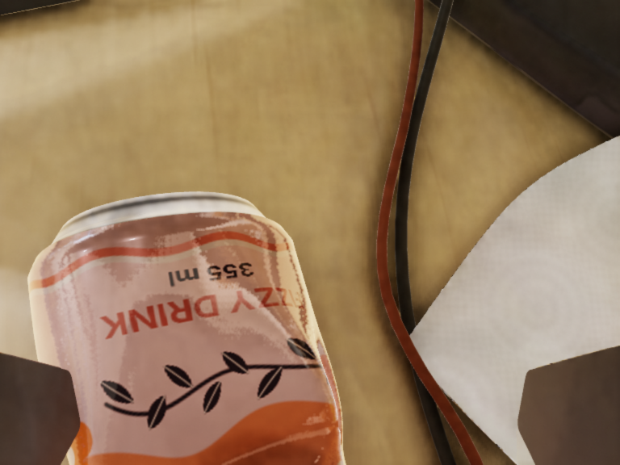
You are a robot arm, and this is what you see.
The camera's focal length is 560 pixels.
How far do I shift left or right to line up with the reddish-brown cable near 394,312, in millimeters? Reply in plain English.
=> The off-center distance of the reddish-brown cable near 394,312 from the gripper centerline is 28 millimeters right.
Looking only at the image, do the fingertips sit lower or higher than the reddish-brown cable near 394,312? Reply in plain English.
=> The fingertips are lower in the image.
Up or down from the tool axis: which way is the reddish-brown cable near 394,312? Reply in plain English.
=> For pointing at the reddish-brown cable near 394,312, the required vertical shift in the gripper's own frame is down.
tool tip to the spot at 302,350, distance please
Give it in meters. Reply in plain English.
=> From the end effector fingertips to the spot at 302,350 it is 0.024 meters.
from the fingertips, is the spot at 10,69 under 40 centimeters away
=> Yes
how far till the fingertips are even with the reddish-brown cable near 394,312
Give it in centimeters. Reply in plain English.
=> For the fingertips to be even with the reddish-brown cable near 394,312, the arm must advance 7.7 centimeters.
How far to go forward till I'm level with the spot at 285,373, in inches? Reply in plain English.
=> To be level with the spot at 285,373, the gripper must still advance 0.8 inches.
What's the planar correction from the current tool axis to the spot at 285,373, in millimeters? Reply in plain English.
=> To line the gripper up with the spot at 285,373 in its own frame, it should move 3 millimeters left and 10 millimeters down.
